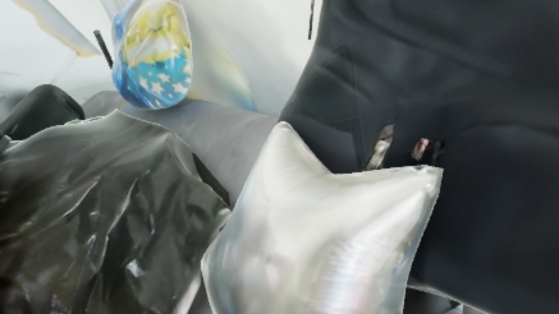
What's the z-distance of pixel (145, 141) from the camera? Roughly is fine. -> 53 centimeters
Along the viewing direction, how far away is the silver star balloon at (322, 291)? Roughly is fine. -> 20 centimeters
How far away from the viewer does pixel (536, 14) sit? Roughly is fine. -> 19 centimeters
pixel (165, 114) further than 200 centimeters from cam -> no
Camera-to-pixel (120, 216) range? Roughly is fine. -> 44 centimeters
